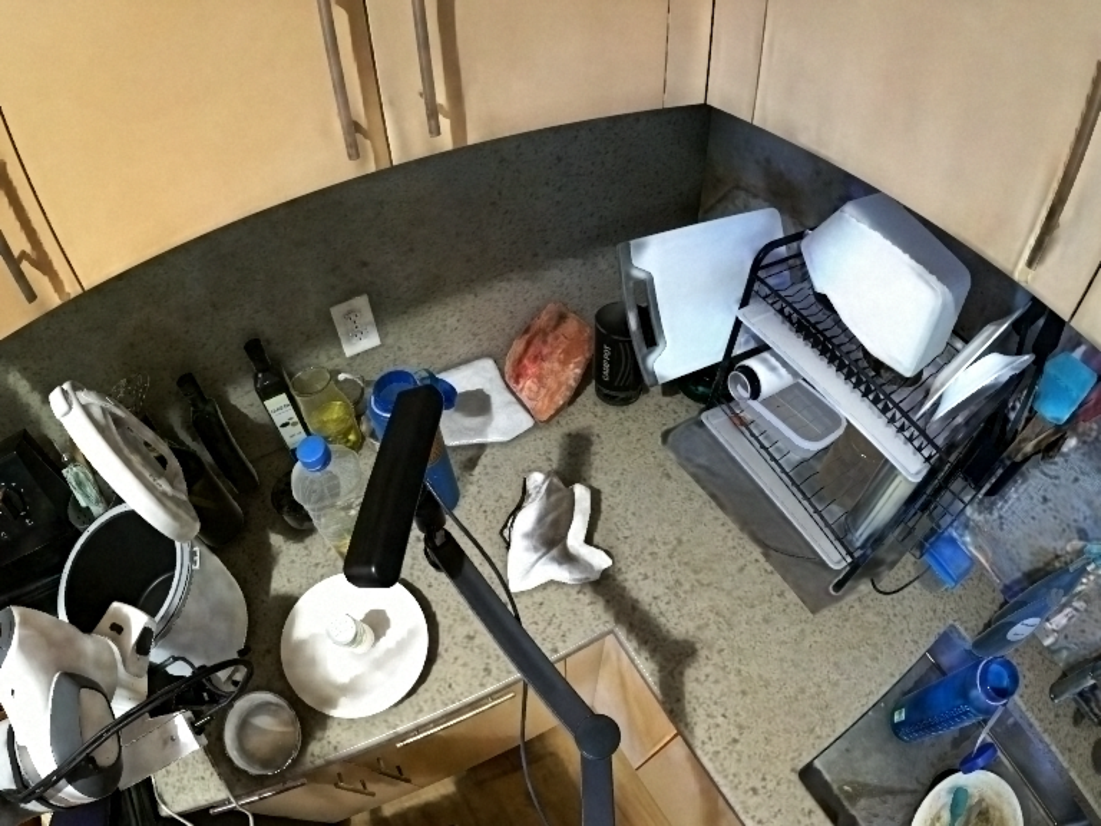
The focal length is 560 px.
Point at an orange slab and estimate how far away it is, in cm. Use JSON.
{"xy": [552, 369], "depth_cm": 105.4}
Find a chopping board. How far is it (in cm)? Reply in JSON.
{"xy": [700, 313], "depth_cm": 90.2}
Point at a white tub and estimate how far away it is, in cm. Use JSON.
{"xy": [905, 280], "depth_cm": 59.4}
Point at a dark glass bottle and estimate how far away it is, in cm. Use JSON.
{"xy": [222, 440], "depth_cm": 85.0}
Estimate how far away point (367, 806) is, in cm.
112.8
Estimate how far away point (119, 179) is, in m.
0.366
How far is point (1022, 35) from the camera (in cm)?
25.7
